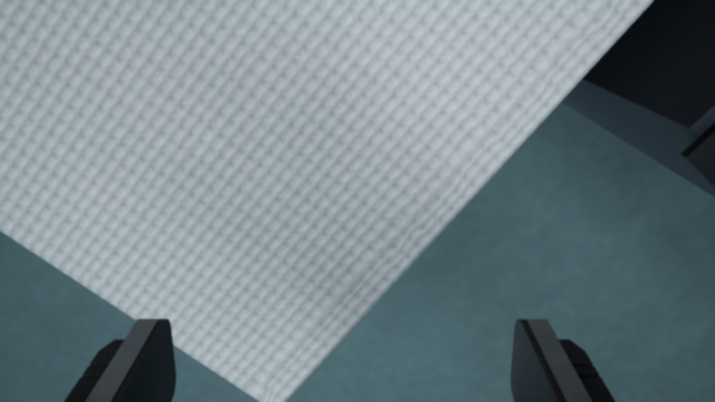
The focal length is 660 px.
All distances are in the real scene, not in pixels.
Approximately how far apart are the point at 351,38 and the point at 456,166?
0.357 feet

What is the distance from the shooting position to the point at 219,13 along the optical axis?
1.332ft

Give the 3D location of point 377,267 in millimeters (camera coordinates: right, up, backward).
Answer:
(14, -47, -463)

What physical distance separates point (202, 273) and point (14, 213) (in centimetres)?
13.3

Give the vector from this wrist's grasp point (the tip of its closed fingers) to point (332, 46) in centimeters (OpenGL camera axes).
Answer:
(-1.2, 13.3, -24.2)

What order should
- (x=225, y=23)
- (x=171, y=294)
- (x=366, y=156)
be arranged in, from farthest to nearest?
(x=171, y=294) > (x=366, y=156) > (x=225, y=23)

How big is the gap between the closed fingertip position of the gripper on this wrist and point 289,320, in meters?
0.31

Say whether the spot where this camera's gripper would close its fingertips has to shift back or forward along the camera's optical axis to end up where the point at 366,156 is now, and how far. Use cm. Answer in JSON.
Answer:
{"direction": "forward", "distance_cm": 26.6}

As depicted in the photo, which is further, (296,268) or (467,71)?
(296,268)

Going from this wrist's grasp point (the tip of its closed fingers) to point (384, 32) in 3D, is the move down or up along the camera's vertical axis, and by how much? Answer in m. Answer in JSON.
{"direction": "up", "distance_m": 0.141}

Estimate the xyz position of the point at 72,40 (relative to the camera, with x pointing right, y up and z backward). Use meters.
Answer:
(-0.178, 0.100, -0.411)

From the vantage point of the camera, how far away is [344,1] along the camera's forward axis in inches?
15.90

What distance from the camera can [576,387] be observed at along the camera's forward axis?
0.432ft

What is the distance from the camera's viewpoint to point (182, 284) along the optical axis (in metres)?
0.47

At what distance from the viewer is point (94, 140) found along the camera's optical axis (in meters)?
0.43

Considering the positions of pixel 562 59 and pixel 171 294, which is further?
pixel 171 294

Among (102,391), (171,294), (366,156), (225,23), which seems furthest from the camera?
(171,294)

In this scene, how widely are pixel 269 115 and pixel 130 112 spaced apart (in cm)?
9.0

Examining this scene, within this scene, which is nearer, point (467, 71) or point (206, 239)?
point (467, 71)

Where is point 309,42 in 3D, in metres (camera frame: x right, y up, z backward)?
(-0.030, 0.100, -0.412)

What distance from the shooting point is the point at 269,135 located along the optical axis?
431 mm

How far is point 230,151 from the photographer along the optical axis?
435mm

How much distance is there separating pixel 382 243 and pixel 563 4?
19.4 centimetres

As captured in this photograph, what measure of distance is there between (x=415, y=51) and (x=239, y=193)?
5.89 inches

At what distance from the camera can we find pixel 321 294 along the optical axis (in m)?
0.47

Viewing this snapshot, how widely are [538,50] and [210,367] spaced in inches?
12.65

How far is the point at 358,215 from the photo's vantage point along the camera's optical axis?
0.45 m
